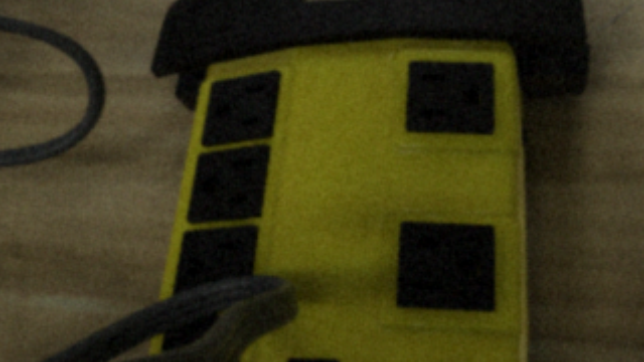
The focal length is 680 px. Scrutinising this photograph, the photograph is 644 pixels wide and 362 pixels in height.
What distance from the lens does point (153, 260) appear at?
27.7 centimetres

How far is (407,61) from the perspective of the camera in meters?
0.22

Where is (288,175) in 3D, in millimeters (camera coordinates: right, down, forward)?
(-10, -2, 221)

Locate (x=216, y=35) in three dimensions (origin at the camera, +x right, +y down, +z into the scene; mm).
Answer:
(-38, -54, 257)

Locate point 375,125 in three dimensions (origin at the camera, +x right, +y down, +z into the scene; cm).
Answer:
(1.8, -1.8, 21.9)

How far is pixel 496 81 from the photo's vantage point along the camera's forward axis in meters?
0.22

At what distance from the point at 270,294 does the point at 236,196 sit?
0.07 metres

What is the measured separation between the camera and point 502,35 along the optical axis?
22.1 cm

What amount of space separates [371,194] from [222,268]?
0.05m

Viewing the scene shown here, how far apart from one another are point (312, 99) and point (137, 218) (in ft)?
0.33

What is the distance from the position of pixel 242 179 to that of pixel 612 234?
0.13m

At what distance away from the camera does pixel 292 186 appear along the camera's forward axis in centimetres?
21.9

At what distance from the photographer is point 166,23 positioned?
0.904 feet

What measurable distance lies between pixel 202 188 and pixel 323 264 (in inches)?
2.07

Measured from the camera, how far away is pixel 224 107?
0.24 m

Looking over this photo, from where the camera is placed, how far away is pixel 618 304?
214 mm

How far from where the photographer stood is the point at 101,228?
0.29 m
